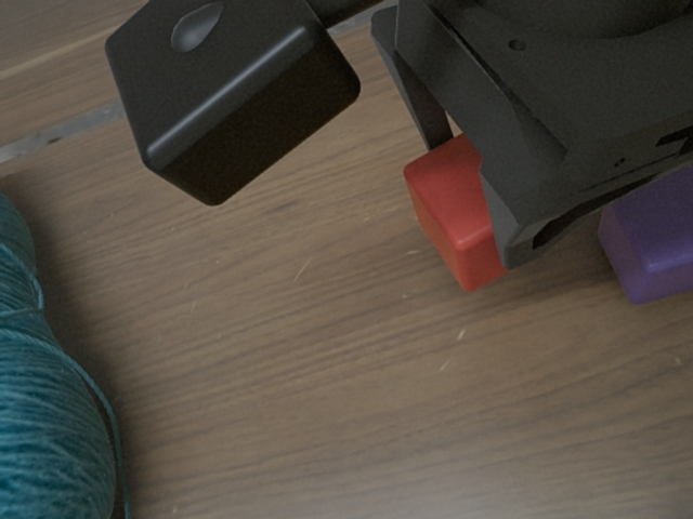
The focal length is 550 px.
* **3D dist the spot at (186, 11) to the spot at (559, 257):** 222mm
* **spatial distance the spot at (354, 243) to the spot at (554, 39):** 202mm
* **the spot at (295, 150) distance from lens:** 356mm
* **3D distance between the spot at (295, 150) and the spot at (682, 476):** 266mm
